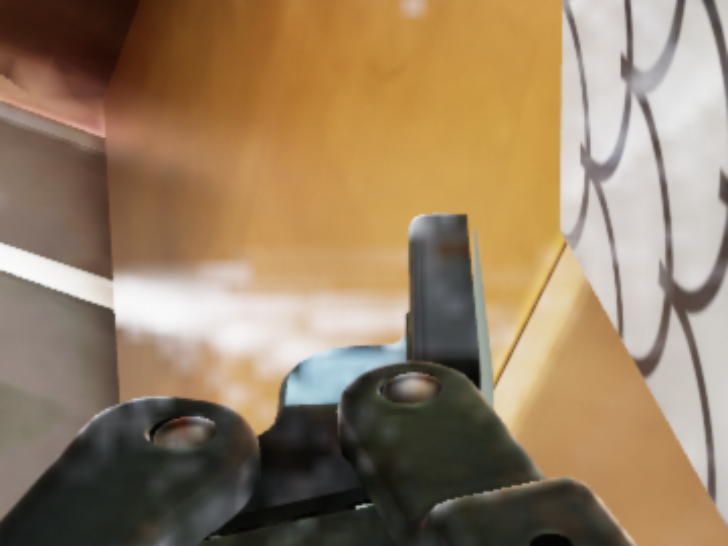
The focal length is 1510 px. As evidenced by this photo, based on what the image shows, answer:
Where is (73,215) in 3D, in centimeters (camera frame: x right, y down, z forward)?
(-19.5, -3.9, 102.8)

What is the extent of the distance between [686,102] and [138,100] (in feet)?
2.554

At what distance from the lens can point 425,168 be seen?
17.59 inches

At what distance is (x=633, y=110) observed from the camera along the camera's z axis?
0.850 feet

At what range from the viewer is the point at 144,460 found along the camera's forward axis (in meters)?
0.116

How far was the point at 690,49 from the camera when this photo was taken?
22.5cm

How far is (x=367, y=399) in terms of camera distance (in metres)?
0.122

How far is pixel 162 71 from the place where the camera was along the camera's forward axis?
3.029 ft

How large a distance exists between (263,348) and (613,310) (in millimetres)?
280

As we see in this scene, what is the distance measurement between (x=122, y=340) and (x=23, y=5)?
395 mm

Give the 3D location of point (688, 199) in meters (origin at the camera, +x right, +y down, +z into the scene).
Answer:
(0.051, -0.012, 0.234)

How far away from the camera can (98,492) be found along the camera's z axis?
0.112 metres

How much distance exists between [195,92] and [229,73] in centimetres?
7.2

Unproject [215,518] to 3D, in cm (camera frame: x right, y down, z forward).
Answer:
(-1.1, 1.8, 11.4)

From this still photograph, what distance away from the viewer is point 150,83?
0.952 metres

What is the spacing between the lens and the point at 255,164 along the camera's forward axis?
641 millimetres

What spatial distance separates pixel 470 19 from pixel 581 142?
156 millimetres
